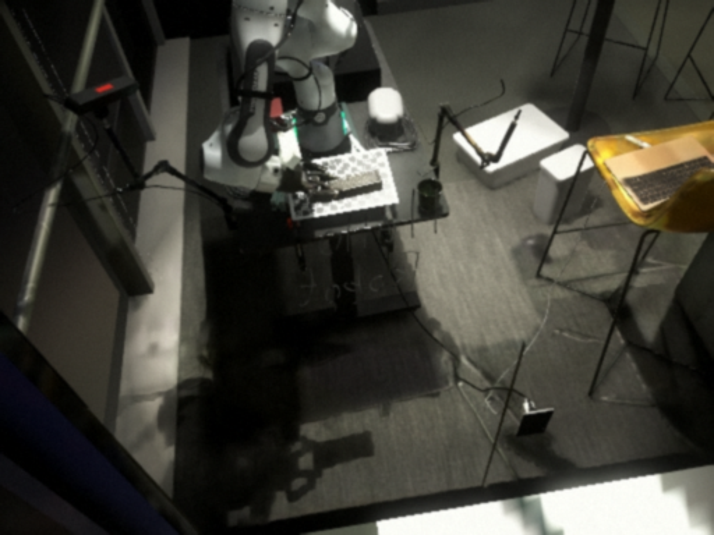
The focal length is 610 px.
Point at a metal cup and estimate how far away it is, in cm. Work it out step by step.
Position in the image: (426, 202)
Opposite edges: (430, 178), (430, 211)
Size in pixels = 211 - 178 = 33 px
True size ≈ 9.4 cm
Depth = focal length × true size / size in pixels = 610 × 9.4 / 33 = 173.8 cm
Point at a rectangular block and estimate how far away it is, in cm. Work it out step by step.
Position in the image: (373, 184)
Opposite edges: (341, 188), (381, 179)
Size in pixels = √((381 - 341)² + (188 - 179)²) = 41 px
True size ≈ 10.2 cm
Depth = focal length × true size / size in pixels = 610 × 10.2 / 41 = 151.8 cm
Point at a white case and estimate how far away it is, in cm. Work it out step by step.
Position in the image: (385, 102)
Opposite edges: (368, 111), (403, 111)
Size in pixels = 403 - 368 = 35 px
True size ≈ 10.8 cm
Depth = focal length × true size / size in pixels = 610 × 10.8 / 35 = 188.2 cm
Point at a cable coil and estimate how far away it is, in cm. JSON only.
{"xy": [412, 127], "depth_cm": 196.0}
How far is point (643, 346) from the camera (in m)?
2.28
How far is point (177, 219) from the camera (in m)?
2.81
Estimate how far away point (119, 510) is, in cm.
155.5
